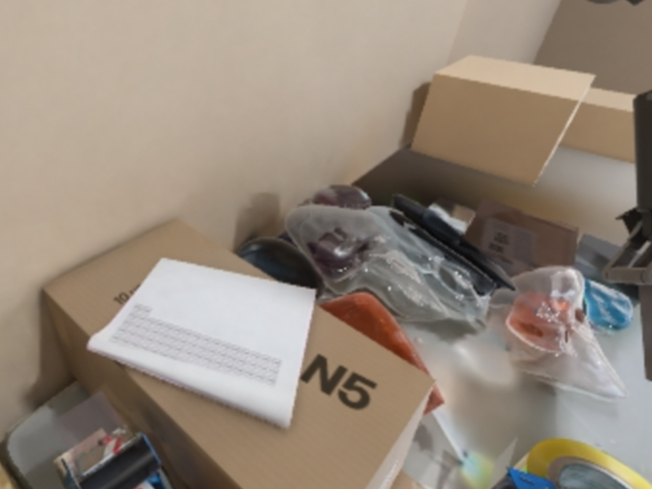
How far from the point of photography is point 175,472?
369 millimetres

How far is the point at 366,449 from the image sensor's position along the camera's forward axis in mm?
336

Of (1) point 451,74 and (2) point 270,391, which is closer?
(2) point 270,391

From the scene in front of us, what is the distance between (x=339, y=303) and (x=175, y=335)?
29.4 cm

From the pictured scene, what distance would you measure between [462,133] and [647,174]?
0.888 m

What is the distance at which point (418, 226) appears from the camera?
2.659ft

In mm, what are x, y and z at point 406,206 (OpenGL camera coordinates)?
(137, 72, -858)

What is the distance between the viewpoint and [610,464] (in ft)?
1.663

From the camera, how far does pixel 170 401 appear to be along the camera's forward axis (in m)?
0.319

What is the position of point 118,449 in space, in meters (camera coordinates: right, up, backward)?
(-0.175, -0.172, -0.307)

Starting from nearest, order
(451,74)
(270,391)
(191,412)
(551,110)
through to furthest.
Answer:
(191,412), (270,391), (551,110), (451,74)

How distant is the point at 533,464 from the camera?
18.95 inches

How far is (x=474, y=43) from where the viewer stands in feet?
5.071

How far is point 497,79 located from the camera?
1151mm

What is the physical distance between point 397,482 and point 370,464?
180 millimetres

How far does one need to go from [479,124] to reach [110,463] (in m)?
1.128

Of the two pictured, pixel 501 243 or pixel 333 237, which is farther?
pixel 501 243

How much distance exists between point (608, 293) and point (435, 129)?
0.590m

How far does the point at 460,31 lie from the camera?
1.355 meters

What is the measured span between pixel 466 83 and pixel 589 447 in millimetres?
870

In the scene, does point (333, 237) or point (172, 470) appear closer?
point (172, 470)

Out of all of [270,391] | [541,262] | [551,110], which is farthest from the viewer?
[551,110]

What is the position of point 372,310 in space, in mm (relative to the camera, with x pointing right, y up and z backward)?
(53, -95, -615)
